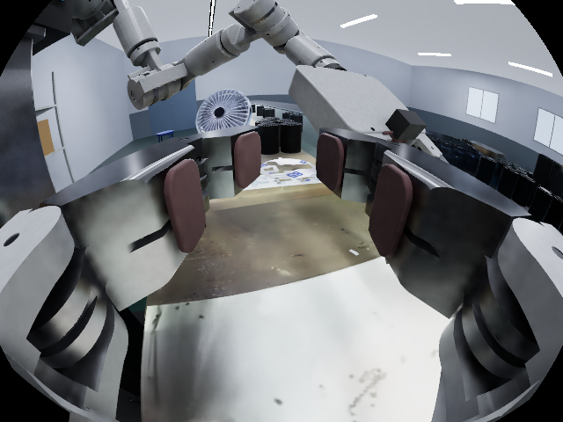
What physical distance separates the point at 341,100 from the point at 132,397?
0.814 m

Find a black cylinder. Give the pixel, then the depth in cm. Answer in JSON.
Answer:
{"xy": [508, 184], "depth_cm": 36.0}

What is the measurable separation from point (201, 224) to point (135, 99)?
20.60 inches

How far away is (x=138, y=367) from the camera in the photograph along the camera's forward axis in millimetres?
288

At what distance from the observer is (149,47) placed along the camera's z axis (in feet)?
1.116

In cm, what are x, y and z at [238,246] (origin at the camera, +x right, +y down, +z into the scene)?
(-5.1, 4.3, 25.2)

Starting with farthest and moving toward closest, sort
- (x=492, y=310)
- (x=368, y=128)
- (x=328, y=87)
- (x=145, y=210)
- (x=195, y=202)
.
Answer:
(x=328, y=87), (x=368, y=128), (x=195, y=202), (x=145, y=210), (x=492, y=310)

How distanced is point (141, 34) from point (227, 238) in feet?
1.758

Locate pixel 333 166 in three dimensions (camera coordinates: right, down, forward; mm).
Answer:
(28, -24, 111)

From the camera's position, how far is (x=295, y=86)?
0.225 m

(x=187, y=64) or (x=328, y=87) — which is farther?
(x=187, y=64)

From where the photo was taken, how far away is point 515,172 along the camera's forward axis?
336 millimetres

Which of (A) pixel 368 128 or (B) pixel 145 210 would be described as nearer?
(B) pixel 145 210

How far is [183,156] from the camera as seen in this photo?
0.064m

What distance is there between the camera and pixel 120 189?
0.041 m

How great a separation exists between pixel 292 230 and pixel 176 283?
15.7cm

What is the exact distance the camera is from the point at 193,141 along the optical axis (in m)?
0.081

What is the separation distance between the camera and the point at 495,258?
0.109ft
